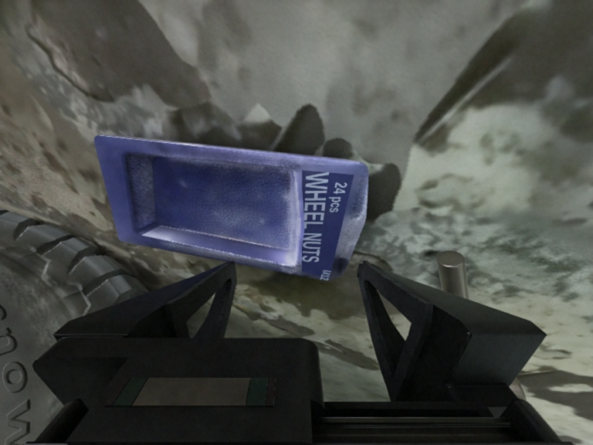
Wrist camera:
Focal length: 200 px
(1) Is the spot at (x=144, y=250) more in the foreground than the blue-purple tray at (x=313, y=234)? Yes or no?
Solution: no
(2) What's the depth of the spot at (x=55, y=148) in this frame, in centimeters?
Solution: The depth is 22.1cm.
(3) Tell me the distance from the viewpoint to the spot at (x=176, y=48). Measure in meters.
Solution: Close to 0.141m.
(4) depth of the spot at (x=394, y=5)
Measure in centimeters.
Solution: Estimated at 10.8cm.
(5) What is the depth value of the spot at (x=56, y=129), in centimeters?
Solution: Maybe 20.5cm.
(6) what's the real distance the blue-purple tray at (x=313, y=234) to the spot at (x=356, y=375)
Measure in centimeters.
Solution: The distance is about 42.6cm.
